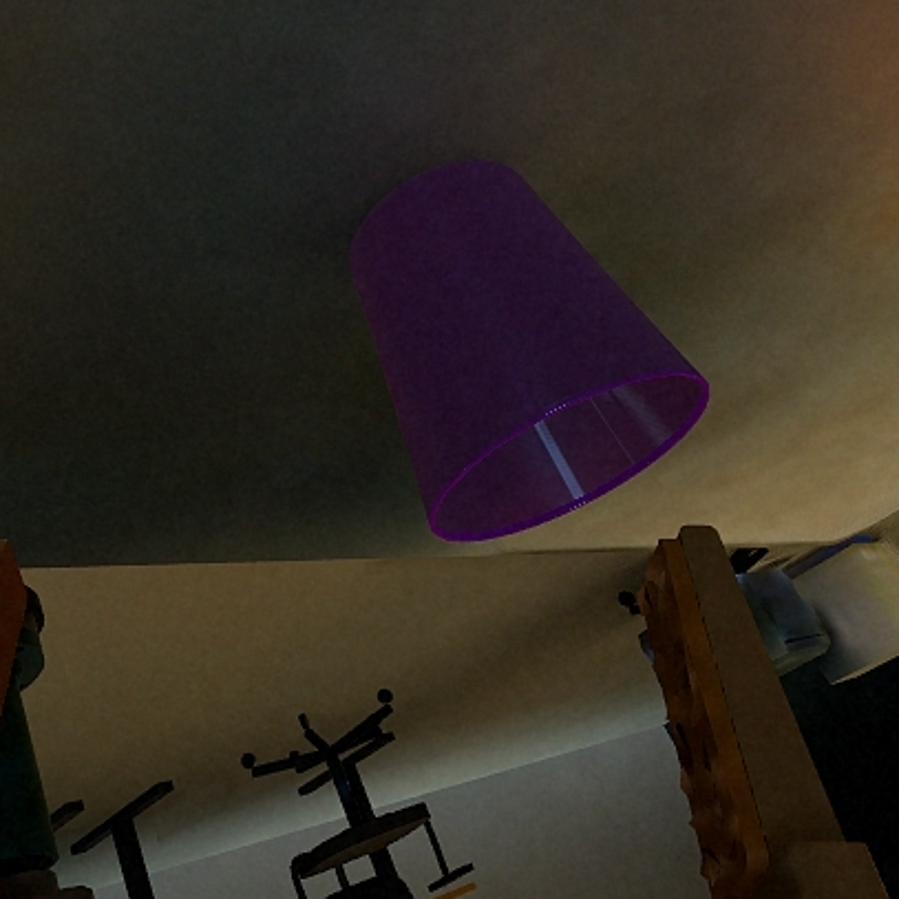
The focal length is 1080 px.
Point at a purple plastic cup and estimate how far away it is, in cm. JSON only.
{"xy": [537, 418], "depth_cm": 24.2}
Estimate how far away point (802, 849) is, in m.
0.092
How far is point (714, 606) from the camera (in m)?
0.114
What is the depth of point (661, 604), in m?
0.117
